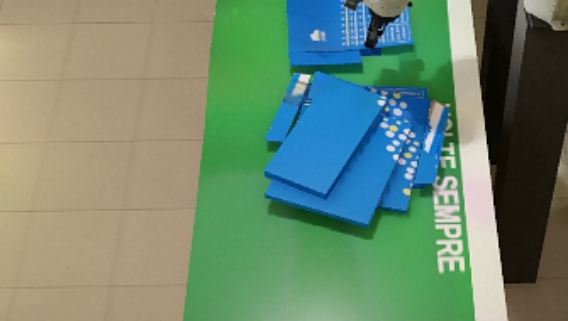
Which is farther from the spot the photo was taken from, the spot at pixel (490,90) or the spot at pixel (519,145)? Answer: the spot at pixel (490,90)
Which is farther from the spot the photo was taken from, the spot at pixel (529,223) or the flat blue box at pixel (377,162)? Answer: the spot at pixel (529,223)
How far is the spot at pixel (331,95) from me, looking through this camera? Answer: 8.1 feet
From the camera, how far is the spot at pixel (316,131)? Answer: 7.9 feet
